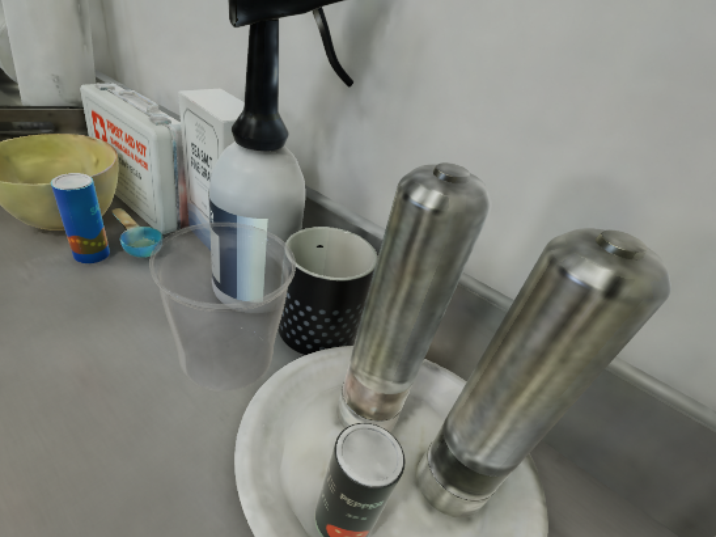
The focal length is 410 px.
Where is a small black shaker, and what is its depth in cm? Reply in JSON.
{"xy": [367, 489], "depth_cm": 21.9}
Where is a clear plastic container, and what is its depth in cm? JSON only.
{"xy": [206, 309], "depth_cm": 28.4}
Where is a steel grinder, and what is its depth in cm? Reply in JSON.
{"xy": [466, 457], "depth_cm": 25.9}
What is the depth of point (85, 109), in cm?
56.4
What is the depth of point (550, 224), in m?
0.307
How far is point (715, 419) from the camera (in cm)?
27.4
